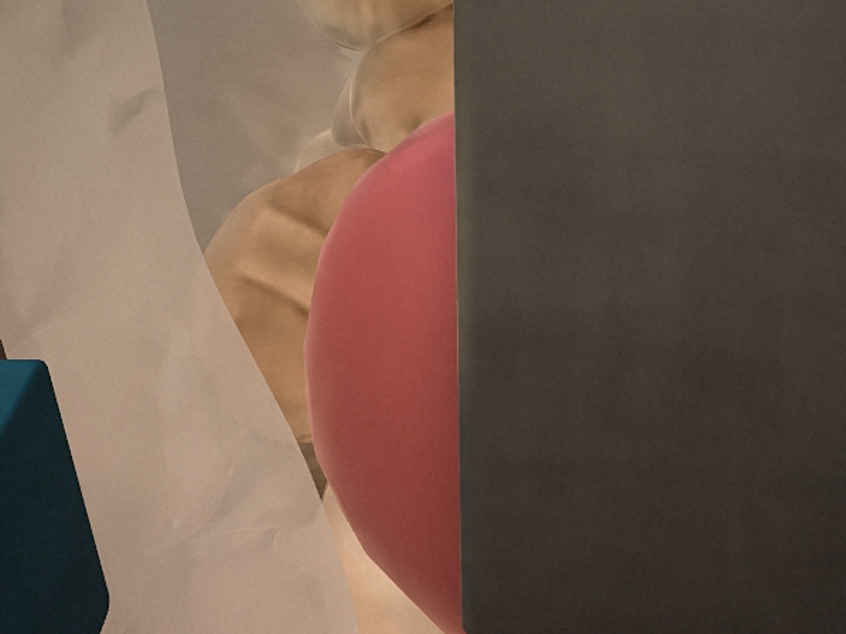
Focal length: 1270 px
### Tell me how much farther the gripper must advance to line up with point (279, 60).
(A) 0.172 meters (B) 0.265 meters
B

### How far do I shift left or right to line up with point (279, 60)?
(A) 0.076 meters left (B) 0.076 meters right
A

